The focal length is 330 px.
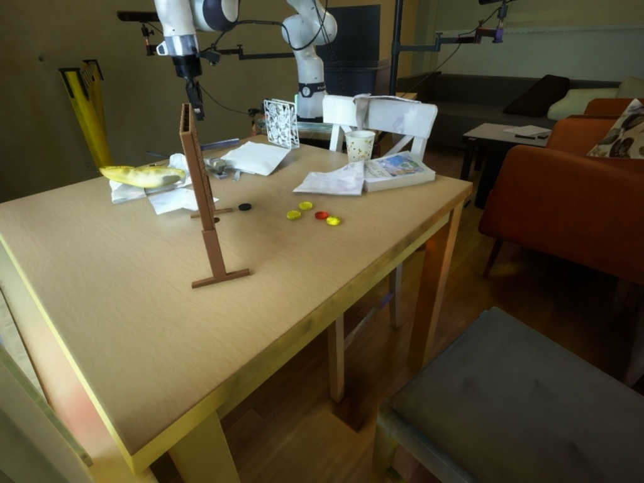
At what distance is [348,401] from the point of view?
3.793 feet

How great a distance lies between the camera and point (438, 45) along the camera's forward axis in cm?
139.4

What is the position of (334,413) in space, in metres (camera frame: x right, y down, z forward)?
(0.044, 0.585, 1.121)

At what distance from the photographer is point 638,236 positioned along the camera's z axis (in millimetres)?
1150

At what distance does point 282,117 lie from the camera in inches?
46.49

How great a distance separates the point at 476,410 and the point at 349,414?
2.037 ft

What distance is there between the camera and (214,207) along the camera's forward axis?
2.514ft

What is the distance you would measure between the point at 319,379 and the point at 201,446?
854 millimetres

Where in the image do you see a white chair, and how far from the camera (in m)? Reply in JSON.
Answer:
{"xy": [414, 123], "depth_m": 1.014}

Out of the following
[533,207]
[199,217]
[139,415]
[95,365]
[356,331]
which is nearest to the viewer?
[139,415]

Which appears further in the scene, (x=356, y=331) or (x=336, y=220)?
(x=356, y=331)

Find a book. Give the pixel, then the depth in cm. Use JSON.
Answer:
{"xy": [397, 168], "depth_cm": 92.1}

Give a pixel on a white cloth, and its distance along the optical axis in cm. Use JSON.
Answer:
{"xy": [359, 102], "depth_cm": 108.8}

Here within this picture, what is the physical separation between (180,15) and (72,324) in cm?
82.7

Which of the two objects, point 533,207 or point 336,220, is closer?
point 336,220

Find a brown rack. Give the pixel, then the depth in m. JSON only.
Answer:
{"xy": [188, 141], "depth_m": 0.445}

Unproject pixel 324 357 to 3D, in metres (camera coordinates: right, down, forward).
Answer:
(0.009, 0.464, 1.317)

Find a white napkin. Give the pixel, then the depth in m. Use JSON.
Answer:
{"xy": [341, 182], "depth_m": 0.883}

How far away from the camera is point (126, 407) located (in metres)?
0.372

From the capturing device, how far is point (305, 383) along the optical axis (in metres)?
1.219

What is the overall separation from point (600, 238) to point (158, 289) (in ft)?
4.858

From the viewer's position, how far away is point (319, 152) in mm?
1171

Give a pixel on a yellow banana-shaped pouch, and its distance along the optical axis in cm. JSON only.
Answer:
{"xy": [149, 176], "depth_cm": 87.9}
